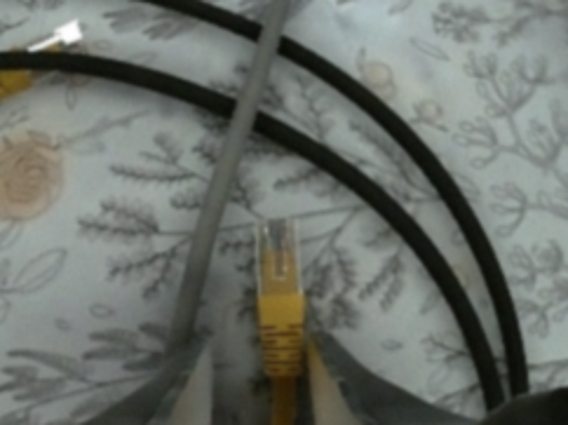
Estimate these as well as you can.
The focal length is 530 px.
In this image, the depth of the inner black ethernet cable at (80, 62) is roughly 14.3 cm.
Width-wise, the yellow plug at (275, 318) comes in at 1.3 cm.
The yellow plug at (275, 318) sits 14.3 cm from the camera.
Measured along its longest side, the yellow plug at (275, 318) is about 4.3 cm.
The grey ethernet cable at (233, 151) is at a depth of 13.8 cm.
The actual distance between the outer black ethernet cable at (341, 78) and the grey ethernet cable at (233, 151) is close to 4.3 cm.
